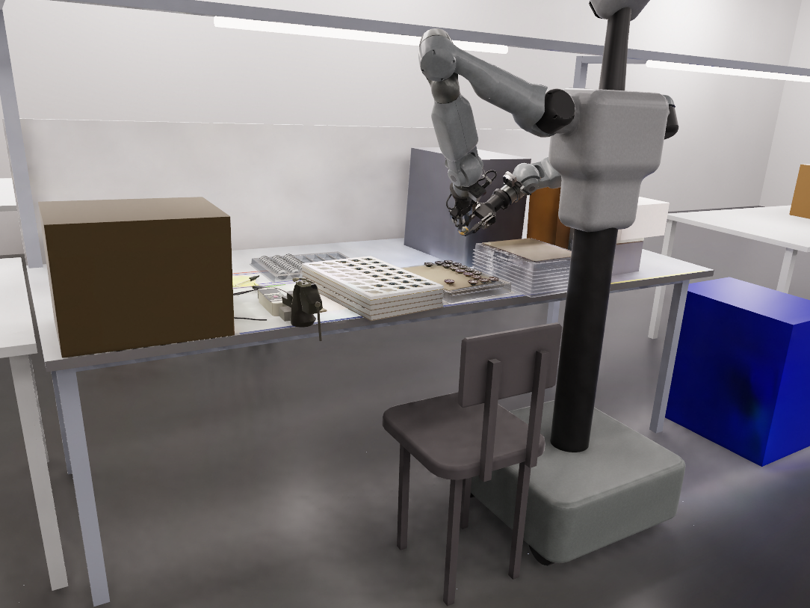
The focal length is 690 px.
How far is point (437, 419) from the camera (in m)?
1.978
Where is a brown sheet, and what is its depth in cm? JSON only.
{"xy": [522, 247], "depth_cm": 236.8}
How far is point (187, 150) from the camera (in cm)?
234.6
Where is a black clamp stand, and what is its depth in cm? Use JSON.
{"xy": [300, 301], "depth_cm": 179.1}
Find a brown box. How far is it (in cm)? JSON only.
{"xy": [123, 285], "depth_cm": 154.3}
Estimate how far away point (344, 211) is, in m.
2.727
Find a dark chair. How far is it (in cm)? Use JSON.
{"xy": [461, 447], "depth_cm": 183.1}
